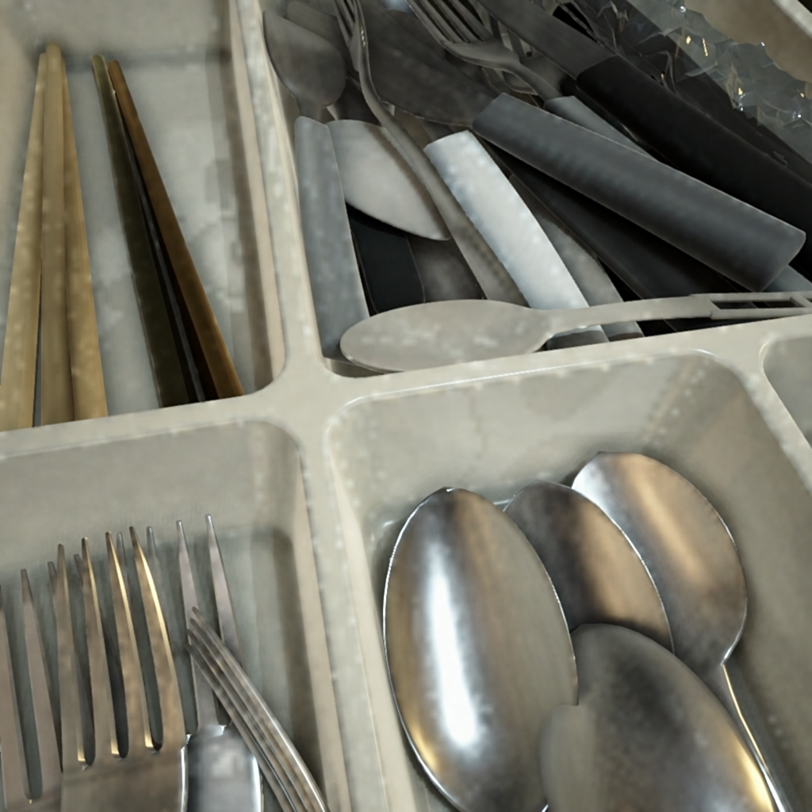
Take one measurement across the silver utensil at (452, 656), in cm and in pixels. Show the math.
Physical size: about 3.7 cm
Endpoints: (387, 668), (569, 635)
Apparent size = sqrt((569 - 387)^2 + (668 - 635)^2) = 185 px
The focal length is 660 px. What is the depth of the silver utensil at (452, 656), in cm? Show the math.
Distance from the camera = focal length * physical size / apparent size = 660 * 3.7 / 185 = 13.2 cm
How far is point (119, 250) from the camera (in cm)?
21.0
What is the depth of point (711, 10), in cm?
26.2
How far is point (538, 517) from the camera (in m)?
0.15
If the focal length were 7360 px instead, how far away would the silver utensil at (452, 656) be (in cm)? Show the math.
Distance from the camera = focal length * physical size / apparent size = 7360 * 3.7 / 185 = 147.2 cm
